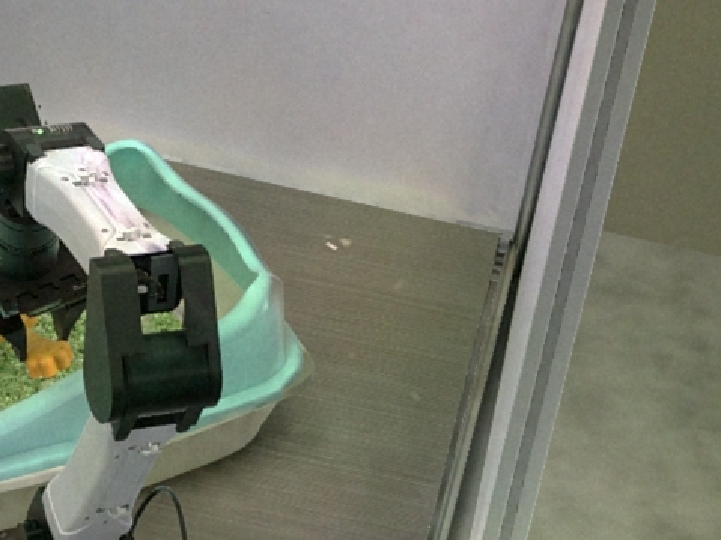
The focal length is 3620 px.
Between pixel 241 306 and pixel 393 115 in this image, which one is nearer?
pixel 241 306

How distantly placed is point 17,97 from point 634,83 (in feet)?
2.670

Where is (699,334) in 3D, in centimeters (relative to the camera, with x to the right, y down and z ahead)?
(45.0, 8.6, 481.8)

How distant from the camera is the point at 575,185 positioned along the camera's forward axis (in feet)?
7.656

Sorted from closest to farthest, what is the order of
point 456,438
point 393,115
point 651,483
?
point 456,438 → point 393,115 → point 651,483

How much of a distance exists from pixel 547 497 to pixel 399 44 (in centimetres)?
109.3

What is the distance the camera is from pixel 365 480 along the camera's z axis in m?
3.268

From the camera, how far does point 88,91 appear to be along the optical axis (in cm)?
363.4

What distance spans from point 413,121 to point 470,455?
1.226 ft

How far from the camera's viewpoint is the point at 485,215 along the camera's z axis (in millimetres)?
3644

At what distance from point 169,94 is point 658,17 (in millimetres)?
1299

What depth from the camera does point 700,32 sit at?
15.662 feet

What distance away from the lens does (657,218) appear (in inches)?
194.98

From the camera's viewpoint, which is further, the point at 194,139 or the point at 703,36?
the point at 703,36

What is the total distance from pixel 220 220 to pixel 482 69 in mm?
399

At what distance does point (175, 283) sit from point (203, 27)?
0.871 metres

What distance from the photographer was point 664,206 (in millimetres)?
4939

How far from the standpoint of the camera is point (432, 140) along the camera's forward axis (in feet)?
11.820

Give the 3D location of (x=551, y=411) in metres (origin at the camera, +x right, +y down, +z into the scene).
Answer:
(0.129, 0.095, 2.439)

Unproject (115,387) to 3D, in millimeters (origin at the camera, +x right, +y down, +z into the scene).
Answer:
(-182, 87, 2688)

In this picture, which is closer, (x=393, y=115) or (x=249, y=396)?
(x=249, y=396)

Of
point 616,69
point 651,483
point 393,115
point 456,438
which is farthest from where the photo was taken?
point 651,483

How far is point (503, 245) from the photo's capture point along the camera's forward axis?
11.889 feet
